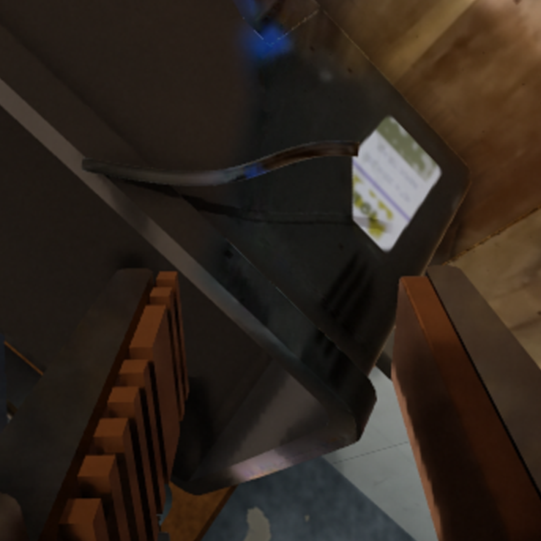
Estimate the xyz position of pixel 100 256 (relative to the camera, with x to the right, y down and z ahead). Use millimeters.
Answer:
(-119, -9, 445)

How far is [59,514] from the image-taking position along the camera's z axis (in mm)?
40

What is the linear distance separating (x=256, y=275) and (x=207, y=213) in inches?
1.33

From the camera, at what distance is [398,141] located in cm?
34.0

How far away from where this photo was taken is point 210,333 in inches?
18.12

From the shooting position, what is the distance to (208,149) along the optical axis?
27.2 centimetres

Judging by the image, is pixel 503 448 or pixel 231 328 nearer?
pixel 503 448

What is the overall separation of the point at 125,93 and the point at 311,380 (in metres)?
0.140

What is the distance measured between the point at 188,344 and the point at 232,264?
21.9 centimetres

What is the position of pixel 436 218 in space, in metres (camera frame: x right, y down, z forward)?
(0.089, -0.027, 0.329)

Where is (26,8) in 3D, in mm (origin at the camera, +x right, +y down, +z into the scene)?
(-96, -102, 257)

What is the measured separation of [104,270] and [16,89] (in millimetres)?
225

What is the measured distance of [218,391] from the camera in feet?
1.461

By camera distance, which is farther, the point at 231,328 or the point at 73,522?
the point at 231,328

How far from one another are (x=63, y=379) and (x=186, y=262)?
188mm

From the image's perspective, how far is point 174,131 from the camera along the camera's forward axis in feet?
0.875

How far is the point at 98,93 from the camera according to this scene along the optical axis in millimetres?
256

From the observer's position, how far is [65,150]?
0.235 metres

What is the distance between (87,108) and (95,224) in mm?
222

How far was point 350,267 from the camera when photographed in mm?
284

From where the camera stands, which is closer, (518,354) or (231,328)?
(518,354)
